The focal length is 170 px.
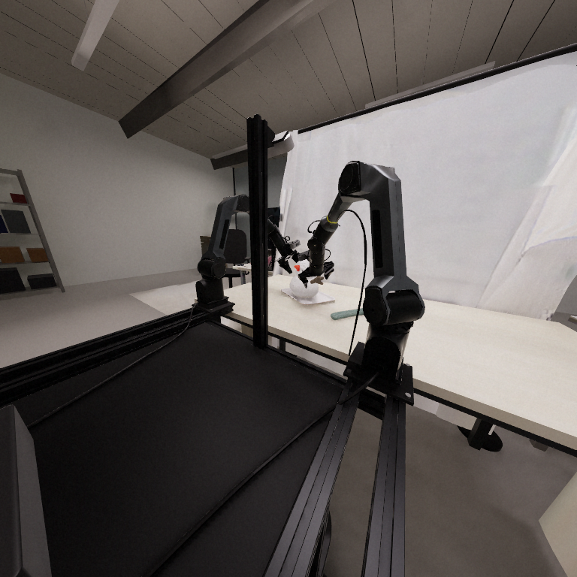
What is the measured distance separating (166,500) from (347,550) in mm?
855

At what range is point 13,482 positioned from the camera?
0.548ft

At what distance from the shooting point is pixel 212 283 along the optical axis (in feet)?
2.108

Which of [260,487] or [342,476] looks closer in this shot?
[260,487]

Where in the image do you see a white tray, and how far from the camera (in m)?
(317,300), 0.867 m

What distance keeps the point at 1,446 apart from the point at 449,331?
3.231 ft

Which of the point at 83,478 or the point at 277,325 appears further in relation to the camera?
the point at 277,325

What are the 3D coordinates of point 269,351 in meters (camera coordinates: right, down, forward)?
(-0.053, 0.176, 0.483)

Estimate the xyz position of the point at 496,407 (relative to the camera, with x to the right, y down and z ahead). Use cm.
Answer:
(40.4, 23.2, 34.0)

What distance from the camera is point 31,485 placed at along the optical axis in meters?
0.193

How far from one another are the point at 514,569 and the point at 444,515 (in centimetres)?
17.9

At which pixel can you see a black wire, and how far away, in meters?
(208, 517), 0.190 meters

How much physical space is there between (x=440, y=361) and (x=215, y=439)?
0.553m

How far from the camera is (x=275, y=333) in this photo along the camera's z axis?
2.001 ft

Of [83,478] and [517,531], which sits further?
[517,531]

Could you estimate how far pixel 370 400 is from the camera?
348mm

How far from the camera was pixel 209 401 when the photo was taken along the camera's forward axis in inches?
12.95

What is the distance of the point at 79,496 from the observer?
20.7cm

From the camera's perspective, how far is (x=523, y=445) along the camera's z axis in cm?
94.4
